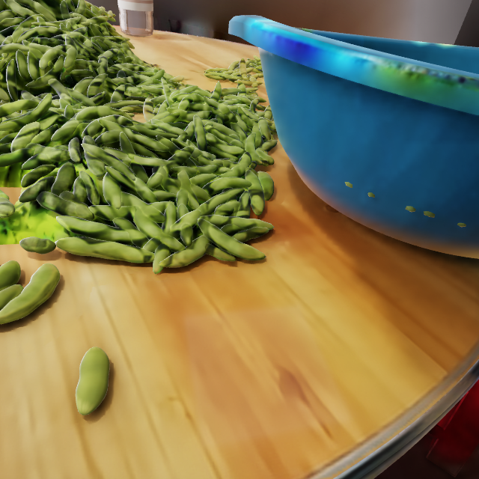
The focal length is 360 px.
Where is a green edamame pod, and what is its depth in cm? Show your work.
Position in the image: (96, 366)
Opposite edges: (87, 414), (98, 347)
Size in pixels = √((98 − 87)² + (414 − 347)²) = 68 px
Actual size ≈ 3.1 cm
Depth = focal length × actual size / size in pixels = 360 × 3.1 / 68 = 16.4 cm
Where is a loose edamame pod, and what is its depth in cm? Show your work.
Position in the image: (48, 278)
Opposite edges: (8, 322), (57, 267)
Size in pixels = √((57 − 8)² + (322 − 267)²) = 74 px
Actual size ≈ 4.0 cm
Depth = focal length × actual size / size in pixels = 360 × 4.0 / 74 = 19.5 cm
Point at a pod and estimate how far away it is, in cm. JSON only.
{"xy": [94, 197], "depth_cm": 25.0}
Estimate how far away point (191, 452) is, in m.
0.144
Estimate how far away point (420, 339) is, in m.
0.205
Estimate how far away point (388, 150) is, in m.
0.205
